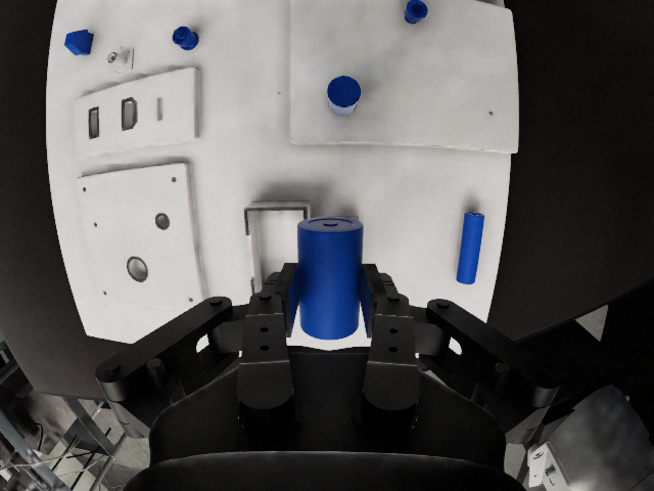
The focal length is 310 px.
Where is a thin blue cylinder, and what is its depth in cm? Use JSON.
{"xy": [475, 228], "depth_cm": 18.8}
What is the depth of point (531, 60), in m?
0.168
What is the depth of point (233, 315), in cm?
11.0
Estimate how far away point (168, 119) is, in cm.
17.6
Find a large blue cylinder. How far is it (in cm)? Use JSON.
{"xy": [326, 259], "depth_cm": 14.0}
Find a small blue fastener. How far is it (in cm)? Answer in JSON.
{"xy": [420, 10], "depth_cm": 13.9}
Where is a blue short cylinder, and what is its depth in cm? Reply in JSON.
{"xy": [346, 89], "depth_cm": 13.3}
